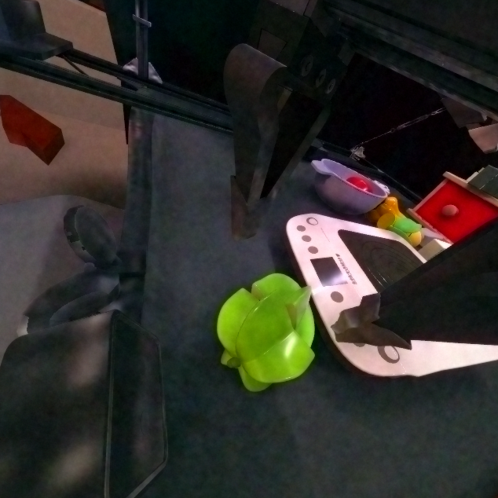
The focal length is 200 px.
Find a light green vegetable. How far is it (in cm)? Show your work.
Position in the image: (261, 339)
Edges: (232, 295), (281, 381)
Size in pixels = sqrt((281 - 232)^2 + (381 - 295)^2) = 99 px
Physical size ≈ 4.7 cm
Depth = focal length * physical size / size in pixels = 200 * 4.7 / 99 = 9.5 cm
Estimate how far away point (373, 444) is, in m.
0.111
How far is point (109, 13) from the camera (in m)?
0.391
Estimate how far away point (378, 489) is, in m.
0.098
